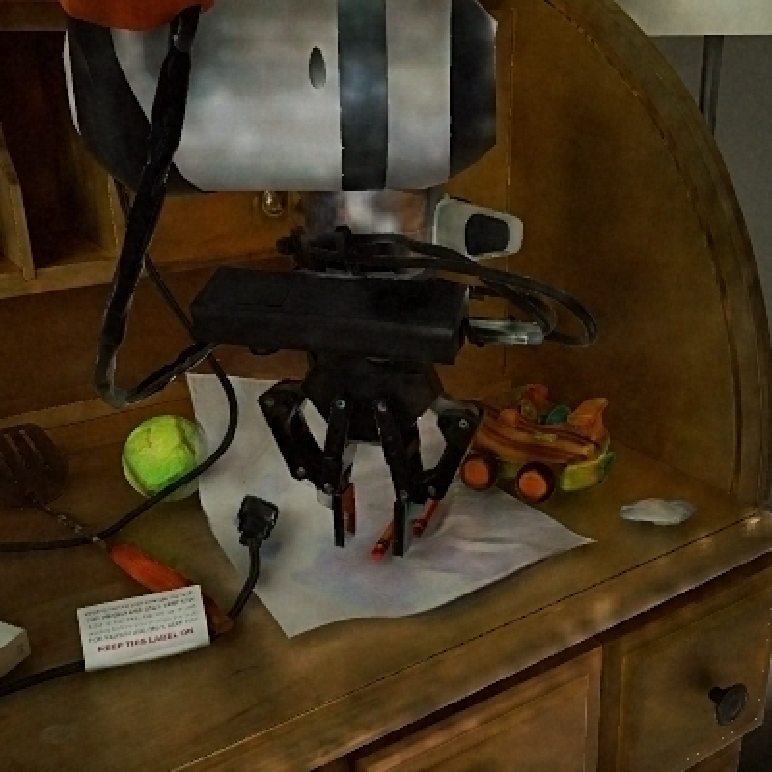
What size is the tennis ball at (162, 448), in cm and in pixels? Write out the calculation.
True size: about 5.8 cm
Endpoints: (125, 474), (196, 427)
Size in pixels = sqrt((196 - 125)^2 + (474 - 427)^2) = 85 px
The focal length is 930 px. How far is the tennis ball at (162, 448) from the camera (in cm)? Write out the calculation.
Distance from the camera = focal length * true size / size in pixels = 930 * 5.8 / 85 = 63.5 cm
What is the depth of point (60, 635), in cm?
52.5
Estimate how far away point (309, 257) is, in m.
0.49
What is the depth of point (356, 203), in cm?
47.4
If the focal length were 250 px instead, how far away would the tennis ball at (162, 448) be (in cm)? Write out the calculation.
Distance from the camera = focal length * true size / size in pixels = 250 * 5.8 / 85 = 17.1 cm
